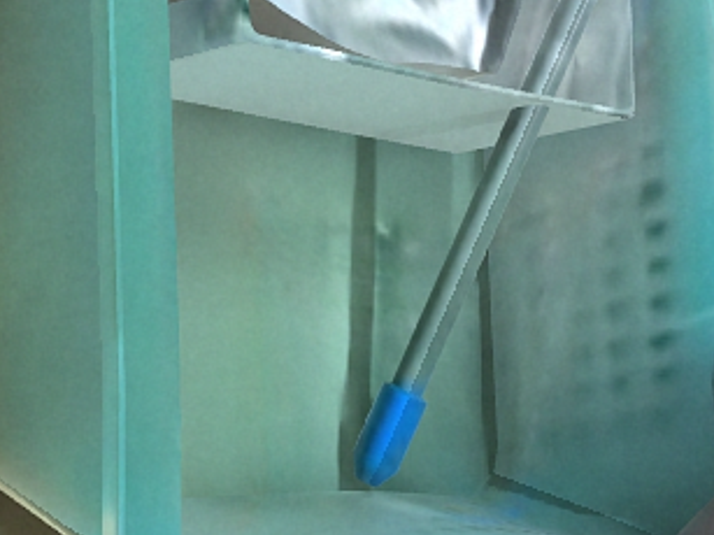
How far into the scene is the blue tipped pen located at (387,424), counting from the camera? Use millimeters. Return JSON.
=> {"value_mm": 332}
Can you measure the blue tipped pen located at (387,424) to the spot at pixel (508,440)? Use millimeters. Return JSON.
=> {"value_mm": 54}
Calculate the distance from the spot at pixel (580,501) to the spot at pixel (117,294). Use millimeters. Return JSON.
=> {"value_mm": 166}
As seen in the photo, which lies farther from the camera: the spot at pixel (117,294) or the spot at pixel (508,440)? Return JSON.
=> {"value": "spot at pixel (508,440)"}
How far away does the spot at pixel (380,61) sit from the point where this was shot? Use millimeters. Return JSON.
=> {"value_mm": 291}
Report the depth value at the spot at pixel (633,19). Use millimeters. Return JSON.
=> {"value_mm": 362}
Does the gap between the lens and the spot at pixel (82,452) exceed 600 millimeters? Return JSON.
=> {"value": false}
